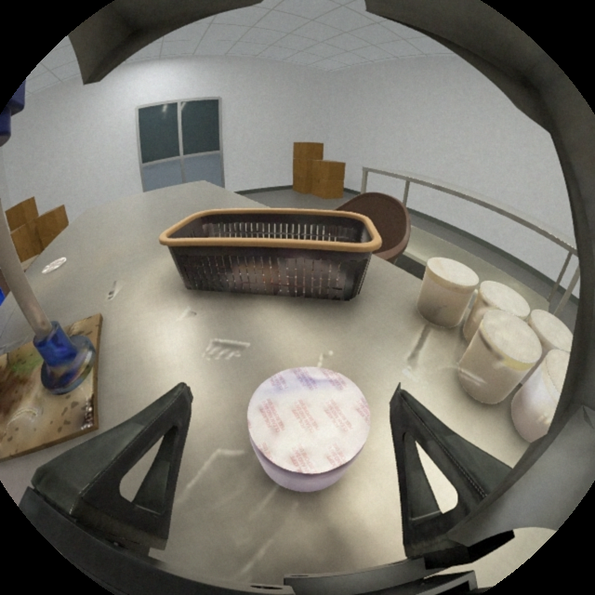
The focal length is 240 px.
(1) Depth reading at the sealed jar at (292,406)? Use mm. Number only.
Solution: 112
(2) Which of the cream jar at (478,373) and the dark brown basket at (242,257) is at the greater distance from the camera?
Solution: dark brown basket
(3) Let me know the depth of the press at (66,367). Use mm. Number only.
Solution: 152
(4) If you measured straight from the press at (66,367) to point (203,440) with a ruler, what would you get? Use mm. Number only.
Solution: 163
